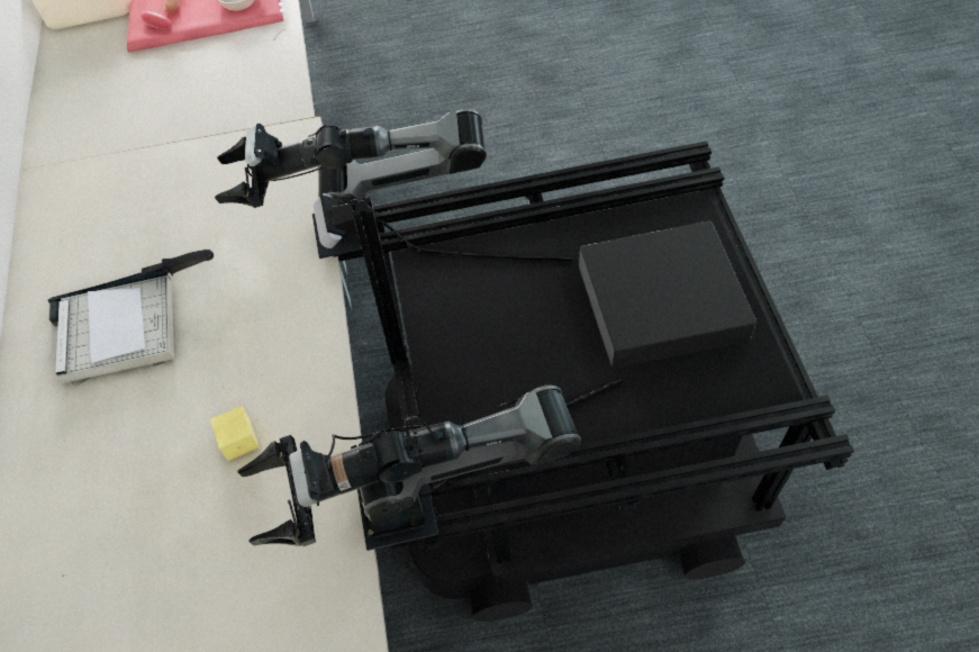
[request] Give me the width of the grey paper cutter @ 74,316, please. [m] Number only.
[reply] 0.2
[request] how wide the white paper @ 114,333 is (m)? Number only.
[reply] 0.1
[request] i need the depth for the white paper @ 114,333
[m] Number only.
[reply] 1.9
